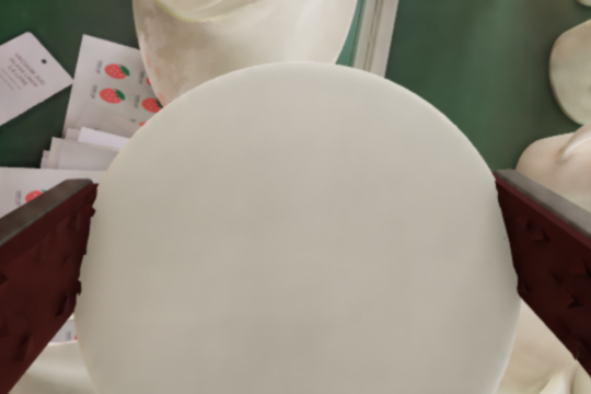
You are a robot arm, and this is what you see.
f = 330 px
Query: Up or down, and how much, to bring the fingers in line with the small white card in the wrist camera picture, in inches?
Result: Target offset 0.3 inches up.
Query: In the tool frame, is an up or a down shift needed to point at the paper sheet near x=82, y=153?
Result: To aim directly at the paper sheet near x=82, y=153, the end effector must shift, in its own frame, down.
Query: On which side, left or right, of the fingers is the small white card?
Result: The small white card? left.
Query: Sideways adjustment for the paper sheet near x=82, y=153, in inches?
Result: Roughly 7.0 inches left for the paper sheet near x=82, y=153.
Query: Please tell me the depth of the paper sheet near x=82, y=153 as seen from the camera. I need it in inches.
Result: The depth is 10.7 inches.
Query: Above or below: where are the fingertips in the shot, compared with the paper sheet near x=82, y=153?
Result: In the shot, the fingertips are below the paper sheet near x=82, y=153.
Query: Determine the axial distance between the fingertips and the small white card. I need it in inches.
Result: Approximately 9.0 inches.
